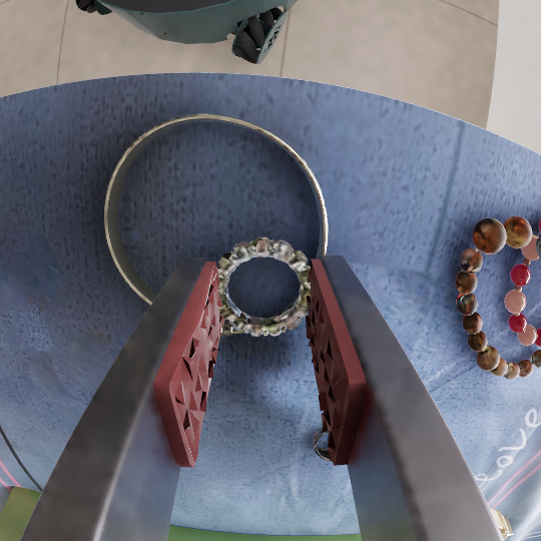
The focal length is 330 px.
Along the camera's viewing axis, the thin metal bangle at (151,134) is 7.1 cm out.
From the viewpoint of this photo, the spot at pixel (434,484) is 2.1 cm away.
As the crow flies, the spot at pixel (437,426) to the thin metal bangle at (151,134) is 7.9 cm.
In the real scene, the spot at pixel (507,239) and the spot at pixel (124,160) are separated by 10.6 cm, point to point.
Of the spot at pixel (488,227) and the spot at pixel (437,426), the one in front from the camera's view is the spot at pixel (437,426).
